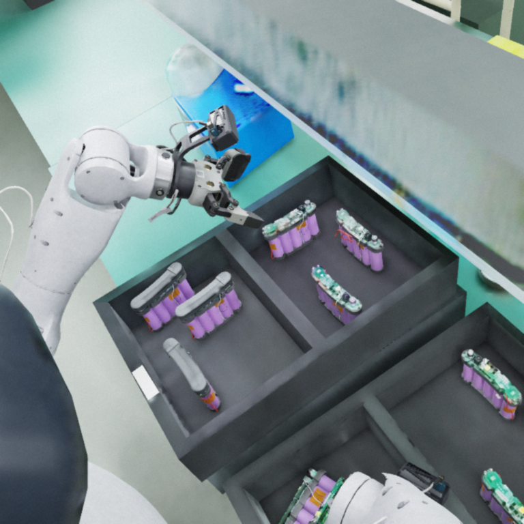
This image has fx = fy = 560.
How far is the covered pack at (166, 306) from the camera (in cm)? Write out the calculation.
True span ≈ 10.8 cm
Edge pixels: (147, 322), (190, 286)
Apparent span = √((190 - 147)² + (322 - 286)²) = 56 px
Distance from the camera = focal length × true span / apparent span = 560 × 10.8 / 56 = 108.0 cm
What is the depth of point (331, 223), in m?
1.16
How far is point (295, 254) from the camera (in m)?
1.13
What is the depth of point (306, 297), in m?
1.06
